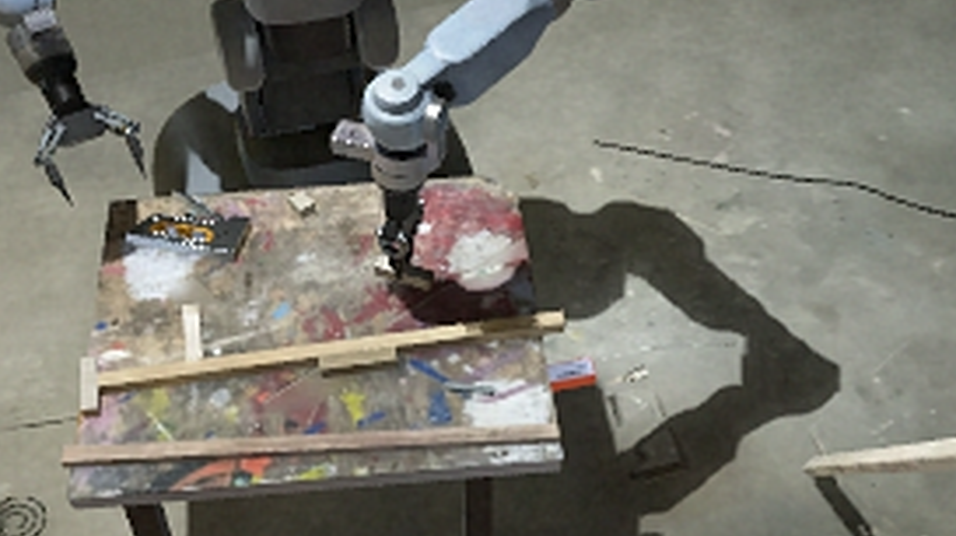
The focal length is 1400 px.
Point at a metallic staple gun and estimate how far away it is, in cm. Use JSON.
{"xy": [215, 236], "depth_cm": 206.2}
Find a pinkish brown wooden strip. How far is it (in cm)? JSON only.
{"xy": [113, 453], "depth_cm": 182.4}
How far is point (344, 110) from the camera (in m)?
2.403
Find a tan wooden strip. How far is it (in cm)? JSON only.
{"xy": [344, 355], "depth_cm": 193.5}
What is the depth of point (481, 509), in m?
2.003
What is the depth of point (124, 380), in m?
1.891
